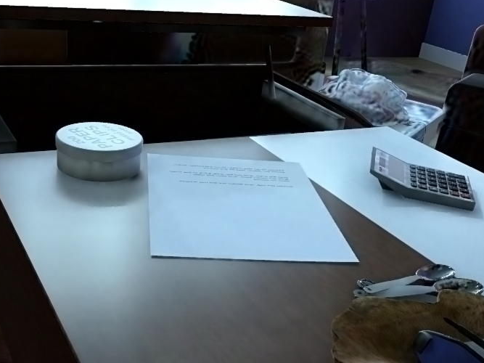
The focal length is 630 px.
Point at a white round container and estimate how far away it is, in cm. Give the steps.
Pixel: (108, 168)
Edge pixels: (57, 164), (140, 168)
Apparent span = √((140 − 57)² + (168 − 164)²) = 83 px
Real span ≈ 10.1 cm
Distance from the camera = focal length × real span ÷ apparent span = 630 × 10.1 ÷ 83 = 76.7 cm
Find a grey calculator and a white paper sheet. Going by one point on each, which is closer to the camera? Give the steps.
Grey calculator: at (403, 178), depth ≈ 84.8 cm
White paper sheet: at (185, 209), depth ≈ 72.4 cm
Comparison: 72.4 < 84.8
Closer to the camera: white paper sheet
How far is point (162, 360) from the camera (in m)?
0.485
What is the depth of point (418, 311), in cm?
50.5
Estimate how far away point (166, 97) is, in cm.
133.6
